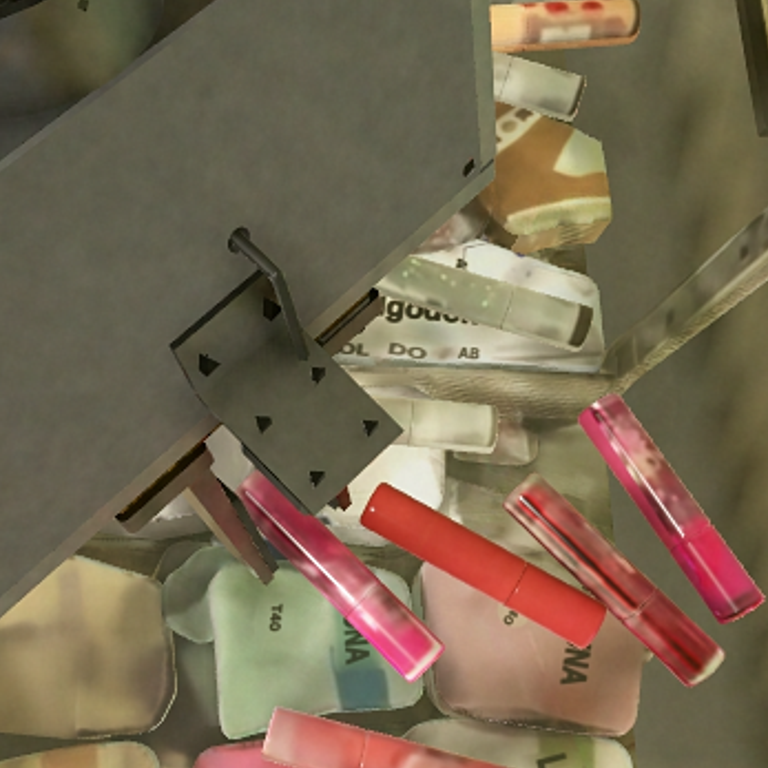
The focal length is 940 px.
[request] Looking at the picture, what's the actual width of the pink lip gloss tube at <618, 421>?
[reply] 0.7 inches.
[request] How broad is the orange red lip gloss at <490, 561>?
[reply] 0.7 inches.
[request] How long is the pink lip gloss tube at <618, 421>, measured along its longest visible side?
[reply] 2.2 inches.
[request] how long the orange red lip gloss at <490, 561> is?
[reply] 2.2 inches.
[request] Let me know the length of the peach lip balm at <549, 32>.
[reply] 1.8 inches.
[request] Quick check: how far is the orange red lip gloss at <490, 561> from the pink lip gloss tube at <618, 421>?
[reply] 2.7 inches.
